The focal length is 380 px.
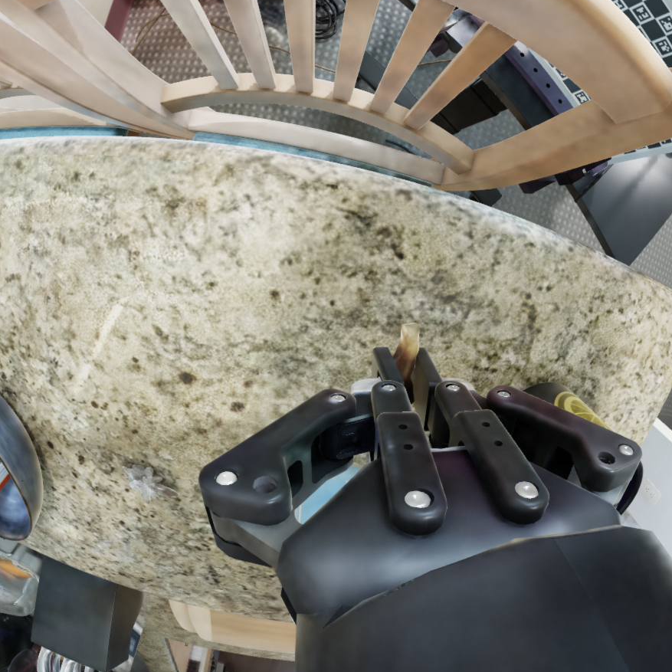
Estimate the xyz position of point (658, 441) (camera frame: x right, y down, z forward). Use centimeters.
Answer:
(136.8, 43.6, 114.9)

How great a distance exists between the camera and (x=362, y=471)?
0.310 feet

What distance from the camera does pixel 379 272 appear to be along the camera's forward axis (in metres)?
0.23

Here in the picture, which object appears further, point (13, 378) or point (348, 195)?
point (13, 378)

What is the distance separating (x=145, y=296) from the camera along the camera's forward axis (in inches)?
9.04

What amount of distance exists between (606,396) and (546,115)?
0.36 metres

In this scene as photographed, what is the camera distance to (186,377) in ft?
0.83

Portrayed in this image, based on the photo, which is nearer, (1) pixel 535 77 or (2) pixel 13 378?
(2) pixel 13 378

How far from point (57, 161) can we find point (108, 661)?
1.977ft

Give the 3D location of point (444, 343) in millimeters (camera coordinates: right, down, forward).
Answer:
(73, 5, 249)

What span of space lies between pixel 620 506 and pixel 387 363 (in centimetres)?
21.6

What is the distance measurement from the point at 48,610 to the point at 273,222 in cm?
60.7

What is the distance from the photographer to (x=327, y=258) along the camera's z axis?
0.23 metres

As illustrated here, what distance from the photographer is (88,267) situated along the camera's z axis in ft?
0.72

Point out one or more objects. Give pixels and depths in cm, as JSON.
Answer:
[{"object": "wooden chair", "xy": [616, 63], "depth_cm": 12.9}]

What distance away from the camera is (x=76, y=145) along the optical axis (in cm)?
19.0

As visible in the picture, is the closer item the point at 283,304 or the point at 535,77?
the point at 283,304

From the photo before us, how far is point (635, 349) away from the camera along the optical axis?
10.10 inches
